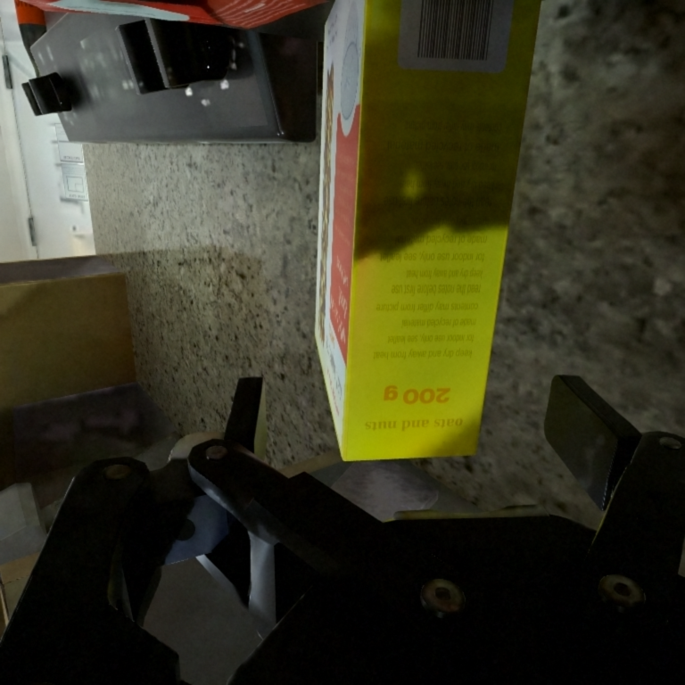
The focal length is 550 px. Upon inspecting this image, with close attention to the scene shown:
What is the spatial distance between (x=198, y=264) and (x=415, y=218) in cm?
61.3

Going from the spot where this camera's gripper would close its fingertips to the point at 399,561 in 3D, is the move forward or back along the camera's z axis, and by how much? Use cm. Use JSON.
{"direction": "back", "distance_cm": 9.4}

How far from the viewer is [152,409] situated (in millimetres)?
1058

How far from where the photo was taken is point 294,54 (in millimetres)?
365

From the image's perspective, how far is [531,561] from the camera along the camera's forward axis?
0.090 m

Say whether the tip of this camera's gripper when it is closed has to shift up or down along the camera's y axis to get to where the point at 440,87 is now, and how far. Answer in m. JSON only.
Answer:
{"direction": "up", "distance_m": 0.084}

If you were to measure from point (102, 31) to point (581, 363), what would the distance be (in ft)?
1.877

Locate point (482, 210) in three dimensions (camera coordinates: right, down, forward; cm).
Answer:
(4.2, -4.0, 16.4)

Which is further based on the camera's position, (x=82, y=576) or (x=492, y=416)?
(x=492, y=416)

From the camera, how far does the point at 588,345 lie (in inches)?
11.59

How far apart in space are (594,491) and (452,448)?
0.058 m

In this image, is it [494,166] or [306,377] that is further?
[306,377]

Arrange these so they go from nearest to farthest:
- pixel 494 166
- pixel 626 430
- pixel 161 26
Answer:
1. pixel 626 430
2. pixel 494 166
3. pixel 161 26

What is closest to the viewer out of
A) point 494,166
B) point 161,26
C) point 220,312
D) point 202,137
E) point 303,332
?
point 494,166

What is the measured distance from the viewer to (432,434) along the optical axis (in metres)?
0.188

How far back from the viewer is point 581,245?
0.944ft

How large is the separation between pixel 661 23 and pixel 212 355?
62.0cm

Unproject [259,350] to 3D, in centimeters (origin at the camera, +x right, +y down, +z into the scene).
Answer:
(-9.5, 1.0, 62.7)

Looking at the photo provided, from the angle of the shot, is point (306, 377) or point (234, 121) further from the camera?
point (306, 377)

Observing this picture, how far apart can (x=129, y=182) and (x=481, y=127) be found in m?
0.887

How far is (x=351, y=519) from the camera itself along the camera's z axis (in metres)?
0.089

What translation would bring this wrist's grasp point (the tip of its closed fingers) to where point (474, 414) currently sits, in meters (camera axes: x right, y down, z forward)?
(0.027, 0.011, 0.012)

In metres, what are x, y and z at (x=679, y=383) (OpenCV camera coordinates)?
(0.160, 0.020, 0.260)

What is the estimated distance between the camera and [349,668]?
0.072m

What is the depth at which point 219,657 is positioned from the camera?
0.265 metres

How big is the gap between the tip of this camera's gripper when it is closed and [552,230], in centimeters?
17.4

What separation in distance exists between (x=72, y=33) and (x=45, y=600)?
2.475 feet
